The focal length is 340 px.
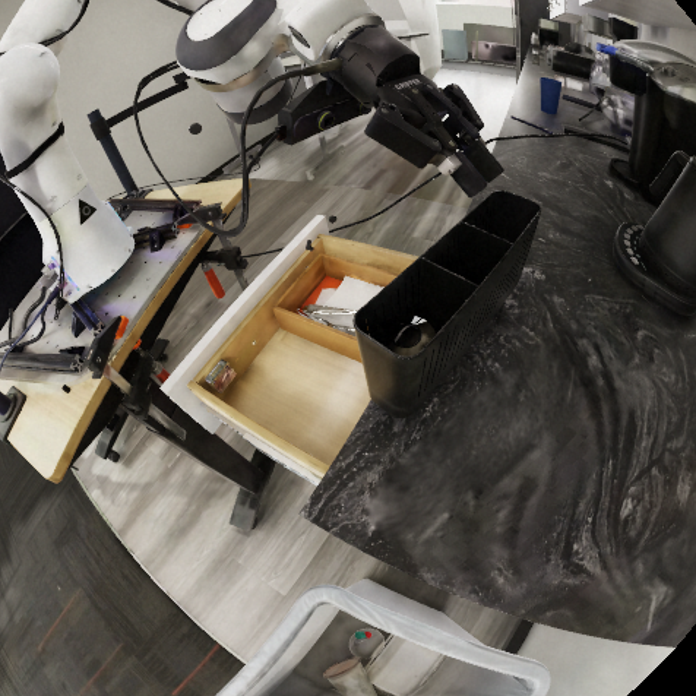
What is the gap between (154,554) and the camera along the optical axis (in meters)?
0.968

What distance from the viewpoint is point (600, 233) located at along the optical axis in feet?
1.416

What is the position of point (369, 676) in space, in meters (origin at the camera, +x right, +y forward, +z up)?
(0.077, 0.512, -0.756)

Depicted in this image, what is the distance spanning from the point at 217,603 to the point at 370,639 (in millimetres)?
621

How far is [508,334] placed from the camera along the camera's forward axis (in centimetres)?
35.3

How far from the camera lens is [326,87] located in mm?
262

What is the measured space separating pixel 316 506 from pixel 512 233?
0.371m

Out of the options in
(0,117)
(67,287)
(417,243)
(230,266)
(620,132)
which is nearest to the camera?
(0,117)

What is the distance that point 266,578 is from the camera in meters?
0.924

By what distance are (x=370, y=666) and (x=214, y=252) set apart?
99.4cm

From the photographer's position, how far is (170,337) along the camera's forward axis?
1.613 metres

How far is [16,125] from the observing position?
187mm

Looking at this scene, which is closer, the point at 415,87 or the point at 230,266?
the point at 415,87

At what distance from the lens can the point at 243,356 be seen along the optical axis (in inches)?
21.05

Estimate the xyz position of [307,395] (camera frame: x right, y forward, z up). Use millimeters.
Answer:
(-61, 513, -74)

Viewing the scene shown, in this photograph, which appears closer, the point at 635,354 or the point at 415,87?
the point at 415,87

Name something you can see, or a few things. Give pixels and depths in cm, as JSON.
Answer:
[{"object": "black kettle", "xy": [676, 230], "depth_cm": 27.4}, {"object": "paper cup", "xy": [353, 676], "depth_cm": 49.7}, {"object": "wooden box", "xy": [285, 319], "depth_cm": 55.5}, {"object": "black cutlery box", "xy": [439, 277], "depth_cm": 27.9}]

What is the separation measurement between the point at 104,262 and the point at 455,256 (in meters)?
0.495
